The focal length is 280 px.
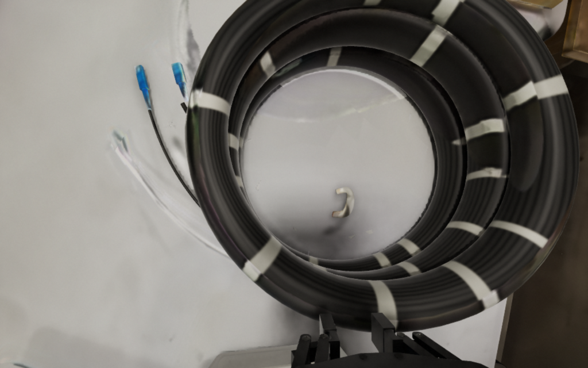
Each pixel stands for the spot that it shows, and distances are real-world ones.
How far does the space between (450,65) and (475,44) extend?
0.028 m

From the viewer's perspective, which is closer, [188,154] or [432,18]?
[188,154]

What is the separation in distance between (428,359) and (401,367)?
0.051 feet

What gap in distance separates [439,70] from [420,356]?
27.3 centimetres

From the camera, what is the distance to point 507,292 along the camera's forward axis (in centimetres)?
21.0

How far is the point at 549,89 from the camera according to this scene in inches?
8.77

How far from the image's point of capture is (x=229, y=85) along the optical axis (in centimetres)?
23.1

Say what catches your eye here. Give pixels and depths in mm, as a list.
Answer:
- off-white curved strip [349,191]: 343 mm

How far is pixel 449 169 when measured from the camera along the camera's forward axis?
0.321 metres

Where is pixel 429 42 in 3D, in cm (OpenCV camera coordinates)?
(13.3, -13.9, 27.4)

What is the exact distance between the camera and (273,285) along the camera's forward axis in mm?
206

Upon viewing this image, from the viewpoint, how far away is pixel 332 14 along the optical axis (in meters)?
0.267

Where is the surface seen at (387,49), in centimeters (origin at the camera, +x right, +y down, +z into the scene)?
(10.1, -14.6, 30.3)

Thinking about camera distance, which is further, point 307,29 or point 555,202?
point 307,29

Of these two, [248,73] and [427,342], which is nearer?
[427,342]

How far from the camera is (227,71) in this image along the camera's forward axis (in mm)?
225

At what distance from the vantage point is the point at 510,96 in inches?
9.73

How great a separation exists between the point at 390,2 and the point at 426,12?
0.034 m
